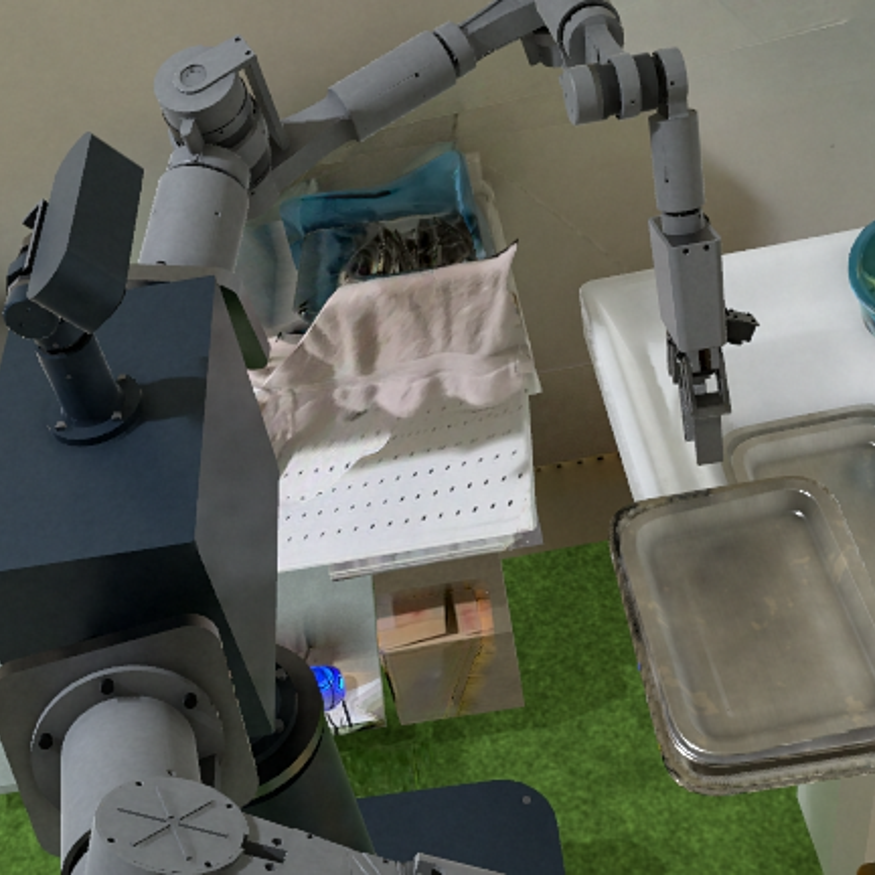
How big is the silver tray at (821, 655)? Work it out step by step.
True size ≈ 18.7 cm
Opposite edges: (650, 650), (872, 585)
Size in the image = sqrt((872 - 650)^2 + (650 - 585)^2) = 231 px
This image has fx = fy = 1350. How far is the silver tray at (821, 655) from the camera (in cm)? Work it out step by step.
Distance = focal length * true size / size in the image = 1350 * 18.7 / 231 = 109.3 cm
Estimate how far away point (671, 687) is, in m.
1.07
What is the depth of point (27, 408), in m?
0.96
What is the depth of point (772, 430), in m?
1.51
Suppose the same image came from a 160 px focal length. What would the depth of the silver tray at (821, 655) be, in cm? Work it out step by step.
Distance = focal length * true size / size in the image = 160 * 18.7 / 231 = 13.0 cm
